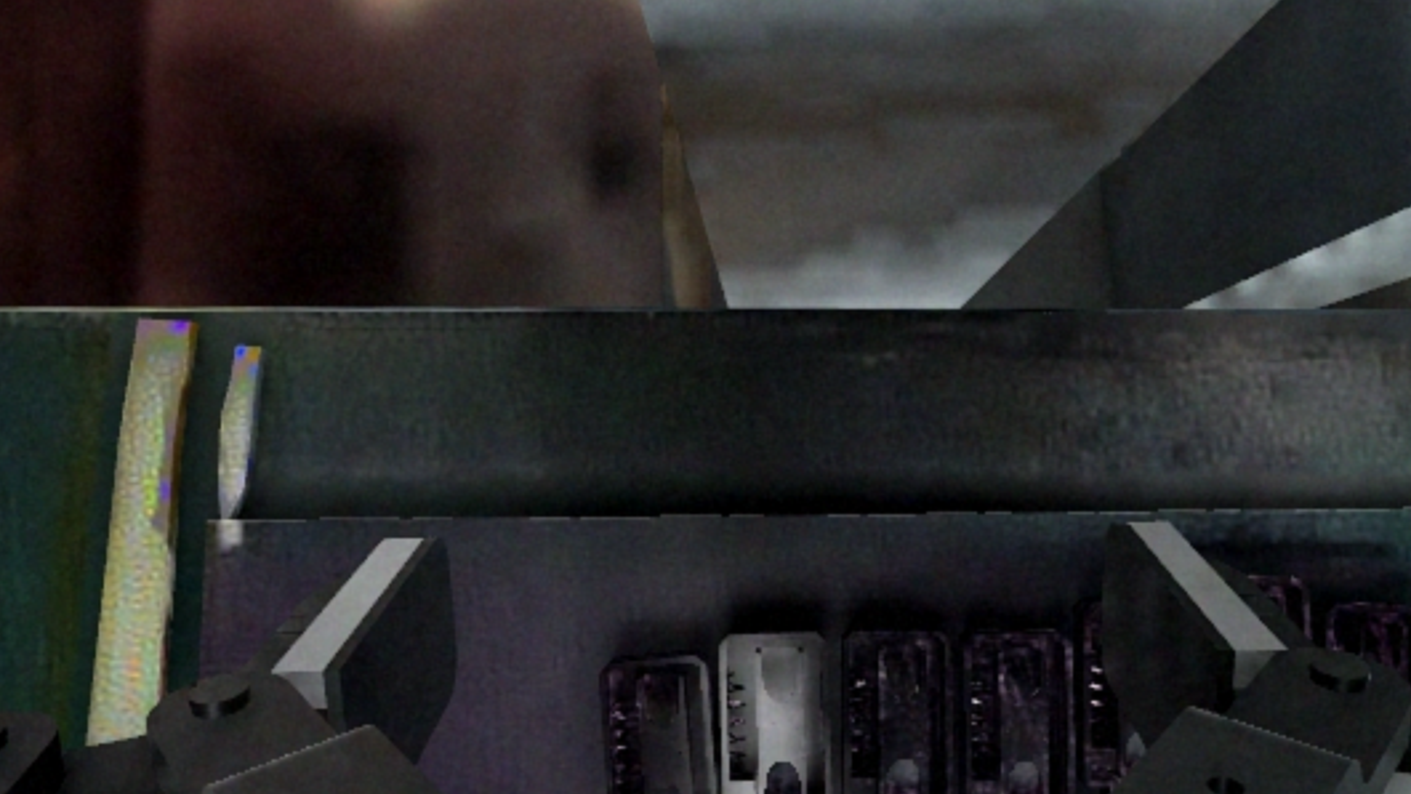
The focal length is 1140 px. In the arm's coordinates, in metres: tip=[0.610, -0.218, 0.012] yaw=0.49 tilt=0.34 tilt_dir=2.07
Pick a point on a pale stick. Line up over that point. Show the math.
Pale stick: pixel (131, 699)
Where the gripper would land: (778, 560)
Error right in the picture ≈ -0.111 m
Error up in the picture ≈ -0.020 m
Picture right, in the arm's axes = (cos(yaw), sin(yaw)) = (cos(0.49), sin(0.49)) = (0.882, 0.471)
Picture up, in the arm's axes = (-sin(yaw), cos(yaw)) = (-0.471, 0.882)
Move = error right × picture right + error up × picture up = -0.111 × (0.882, 0.471) + (-0.020) × (-0.471, 0.882) = (-0.088, -0.070) m
Goal = tip + move = (0.610, -0.218) + (-0.088, -0.070) = (0.522, -0.288) m
Distance to move = √((-0.088)² + (-0.070)²) = 0.112 m
Lined up to begin with (within 0.02 m)? 0.112 ≥ 0.02, so no
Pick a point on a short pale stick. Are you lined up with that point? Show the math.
Short pale stick: pixel (243, 443)
Where the gripper would land: (778, 560)
Error right in the picture ≈ -0.093 m
Error up in the picture ≈ 0.023 m
Picture right, in the arm's axes = (cos(yaw), sin(yaw)) = (cos(0.49), sin(0.49)) = (0.882, 0.471)
Picture up, in the arm's axes = (-sin(yaw), cos(yaw)) = (-0.471, 0.882)
Move = error right × picture right + error up × picture up = -0.093 × (0.882, 0.471) + 0.023 × (-0.471, 0.882) = (-0.093, -0.024) m
Goal = tip + move = (0.610, -0.218) + (-0.093, -0.024) = (0.517, -0.242) m
Distance to move = √((-0.093)² + (-0.024)²) = 0.096 m
Lined up (within 0.02 m)? 0.096 ≥ 0.02, so no
